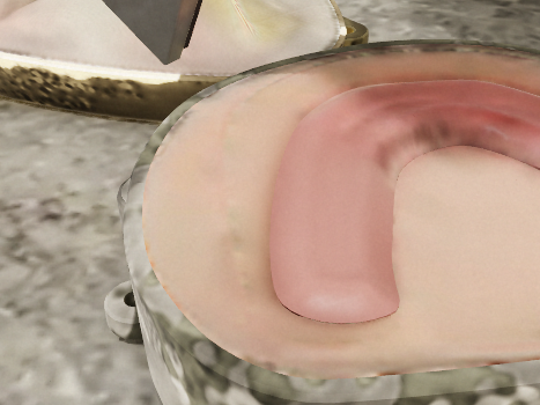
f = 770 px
(1) From this vantage point, how far off is the surface at 178,351 in centimetres?
Solution: 10.1cm
(2) Judge whether the surface at 74,396 lies more than 7cm away from the camera.
Solution: yes
(3) How far off is the surface at 74,396 from the surface at 174,233 in centimetres?
Solution: 4.2cm
